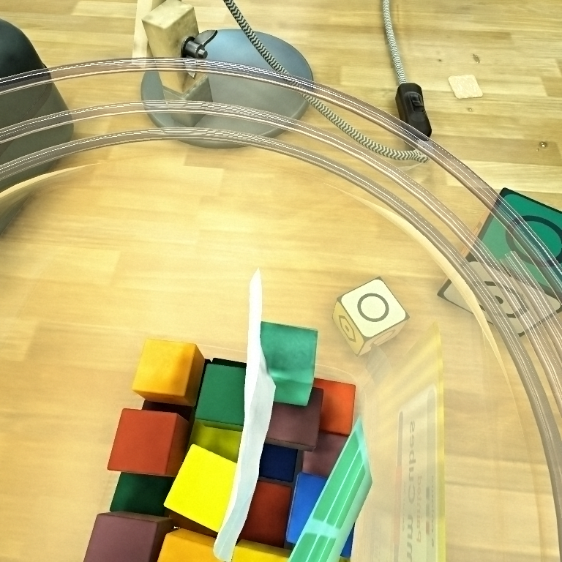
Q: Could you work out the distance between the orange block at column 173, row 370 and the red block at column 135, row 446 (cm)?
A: About 3.4 centimeters.
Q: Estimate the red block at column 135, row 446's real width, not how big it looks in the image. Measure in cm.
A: 3.2 centimeters, roughly.
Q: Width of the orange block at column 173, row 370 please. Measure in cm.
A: 3.2 centimeters or so.
